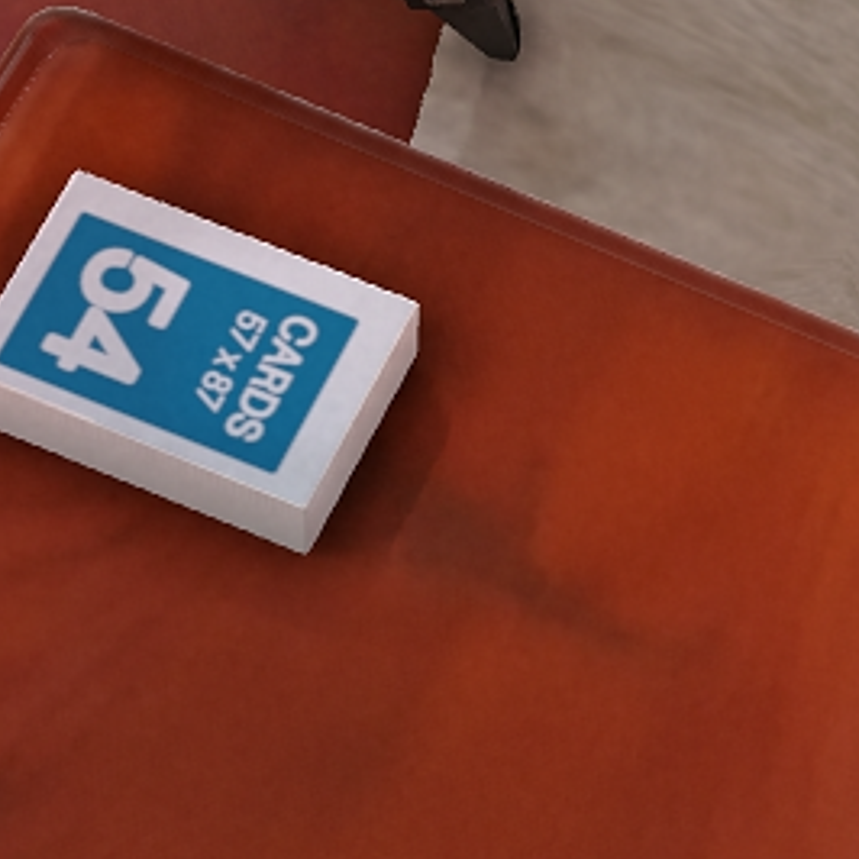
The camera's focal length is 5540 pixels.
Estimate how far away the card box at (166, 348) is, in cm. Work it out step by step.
Real span ≈ 8.0 cm
Opposite edges: (6, 284), (371, 432)
Span in the image = √((371 − 6)² + (432 − 284)²) = 394 px
Distance from the camera = focal length × real span ÷ span in the image = 5540 × 8.0 ÷ 394 = 112.5 cm
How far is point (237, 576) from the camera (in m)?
1.106
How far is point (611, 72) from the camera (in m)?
1.329
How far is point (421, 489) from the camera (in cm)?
111.6
